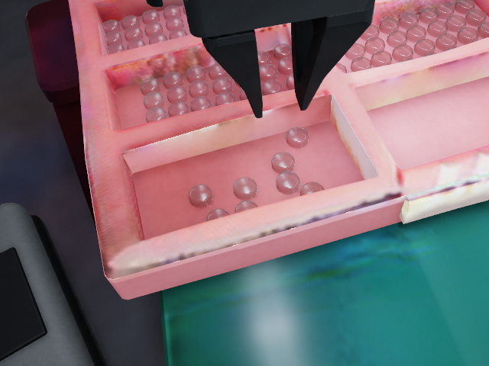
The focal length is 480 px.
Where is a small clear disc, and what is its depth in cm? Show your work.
Position in the image: (199, 194)
Endpoints: (188, 196), (213, 196)
Size in pixels = 213 − 188 = 25 px
Actual size ≈ 1.4 cm
Distance from the camera = focal length × actual size / size in pixels = 480 × 1.4 / 25 = 26.9 cm
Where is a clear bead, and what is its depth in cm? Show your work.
Position in the image: (280, 166)
Endpoints: (271, 164), (294, 159)
Size in pixels = √((294 − 271)² + (164 − 159)²) = 24 px
Actual size ≈ 1.4 cm
Distance from the camera = focal length × actual size / size in pixels = 480 × 1.4 / 24 = 28.0 cm
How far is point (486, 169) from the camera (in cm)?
25.9
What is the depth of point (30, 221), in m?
1.000
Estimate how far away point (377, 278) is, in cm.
25.9
